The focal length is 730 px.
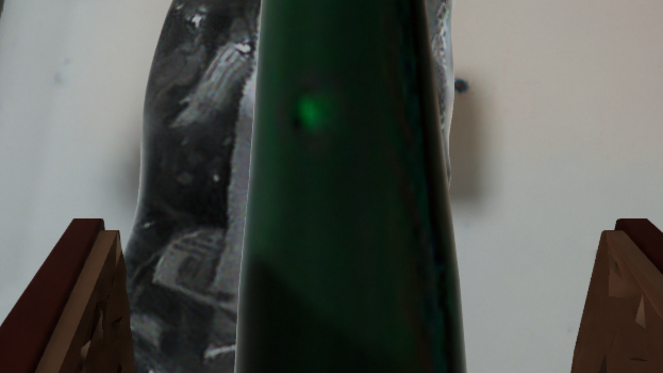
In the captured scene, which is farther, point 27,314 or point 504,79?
point 504,79

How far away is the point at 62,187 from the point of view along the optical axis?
32.8cm

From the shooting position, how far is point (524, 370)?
36.8 cm

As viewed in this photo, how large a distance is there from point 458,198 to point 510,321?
66 millimetres

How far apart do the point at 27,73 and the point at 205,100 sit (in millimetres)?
116

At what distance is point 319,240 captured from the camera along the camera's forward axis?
0.09 m

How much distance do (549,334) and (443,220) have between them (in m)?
0.30

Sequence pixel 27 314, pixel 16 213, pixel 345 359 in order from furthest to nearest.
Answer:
pixel 16 213 > pixel 345 359 > pixel 27 314

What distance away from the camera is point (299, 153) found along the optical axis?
91 millimetres

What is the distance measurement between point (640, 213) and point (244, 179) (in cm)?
24.7

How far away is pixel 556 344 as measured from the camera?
37.6cm

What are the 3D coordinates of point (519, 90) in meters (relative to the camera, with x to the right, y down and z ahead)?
(0.101, -0.052, 0.405)

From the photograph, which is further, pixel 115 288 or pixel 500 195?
pixel 500 195

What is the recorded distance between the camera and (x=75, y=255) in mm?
74

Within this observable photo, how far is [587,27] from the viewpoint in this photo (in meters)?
0.43

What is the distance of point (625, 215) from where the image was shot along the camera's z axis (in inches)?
15.91

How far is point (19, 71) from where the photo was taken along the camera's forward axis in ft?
1.10

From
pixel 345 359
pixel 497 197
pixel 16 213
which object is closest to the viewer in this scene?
pixel 345 359

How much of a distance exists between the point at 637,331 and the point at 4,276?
295 millimetres

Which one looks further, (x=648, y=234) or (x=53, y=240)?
(x=53, y=240)

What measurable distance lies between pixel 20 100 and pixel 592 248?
29.7cm

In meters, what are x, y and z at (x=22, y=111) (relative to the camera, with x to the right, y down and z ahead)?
(-0.143, -0.035, 0.331)

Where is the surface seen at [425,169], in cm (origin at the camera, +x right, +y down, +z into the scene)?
(1.2, -0.2, 9.4)
